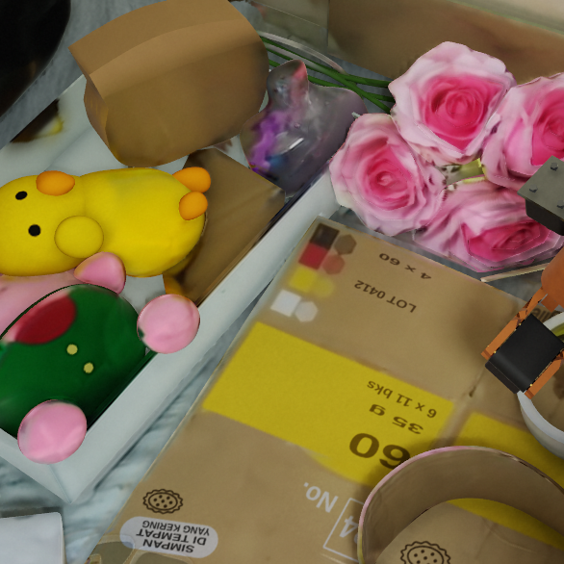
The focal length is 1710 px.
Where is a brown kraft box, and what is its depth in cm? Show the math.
Position in the image: (164, 85)
Endpoints: (86, 112), (262, 42)
Apparent size = sqrt((262 - 86)^2 + (112 - 42)^2) = 189 px
Actual size: about 12.3 cm
Depth = focal length * actual size / apparent size = 1710 * 12.3 / 189 = 111.3 cm
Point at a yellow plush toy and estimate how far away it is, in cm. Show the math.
Position in the image: (142, 208)
Endpoints: (69, 174), (70, 269)
Apparent size = sqrt((70 - 69)^2 + (269 - 174)^2) = 95 px
Actual size: about 5.9 cm
Depth = focal length * actual size / apparent size = 1710 * 5.9 / 95 = 106.2 cm
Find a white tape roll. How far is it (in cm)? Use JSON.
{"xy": [550, 435], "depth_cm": 99.0}
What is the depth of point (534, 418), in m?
0.997
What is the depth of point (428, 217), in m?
1.123
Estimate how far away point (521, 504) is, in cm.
98.2
